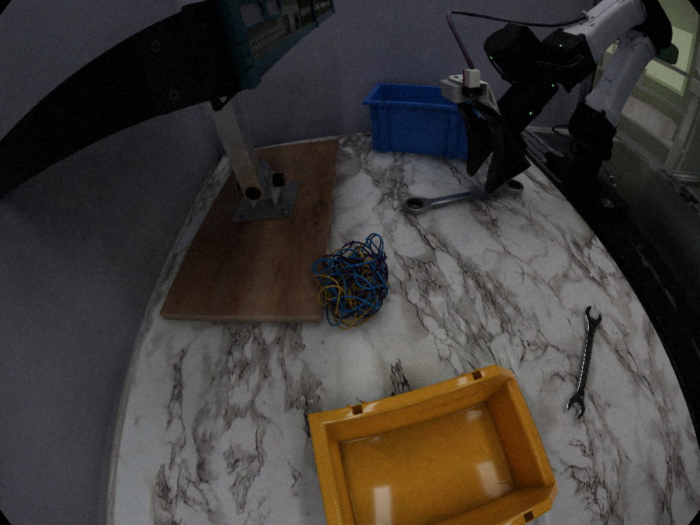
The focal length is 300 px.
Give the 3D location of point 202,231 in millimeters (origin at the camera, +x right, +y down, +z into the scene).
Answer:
(-240, -50, 436)

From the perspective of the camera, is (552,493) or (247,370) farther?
(247,370)

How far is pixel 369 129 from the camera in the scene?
687 millimetres

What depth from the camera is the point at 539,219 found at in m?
0.41

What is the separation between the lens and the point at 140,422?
0.24m

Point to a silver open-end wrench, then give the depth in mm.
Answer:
(591, 322), 272 mm

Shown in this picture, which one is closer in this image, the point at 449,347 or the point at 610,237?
the point at 449,347

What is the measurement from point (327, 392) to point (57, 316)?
0.31 metres

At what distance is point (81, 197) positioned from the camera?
0.815 feet

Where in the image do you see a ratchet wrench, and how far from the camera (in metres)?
(506, 188), 0.449 metres

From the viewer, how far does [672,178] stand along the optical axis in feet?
1.65

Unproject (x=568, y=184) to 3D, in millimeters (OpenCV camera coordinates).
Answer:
(441, -157, 469)

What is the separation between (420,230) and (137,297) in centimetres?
42.7

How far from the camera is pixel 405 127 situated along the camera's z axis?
0.53m

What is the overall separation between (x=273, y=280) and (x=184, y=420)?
198 mm

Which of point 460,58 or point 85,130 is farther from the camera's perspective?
point 460,58

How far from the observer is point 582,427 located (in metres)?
0.20

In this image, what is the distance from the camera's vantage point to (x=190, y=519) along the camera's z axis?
0.18 m

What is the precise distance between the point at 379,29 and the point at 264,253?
0.54 m
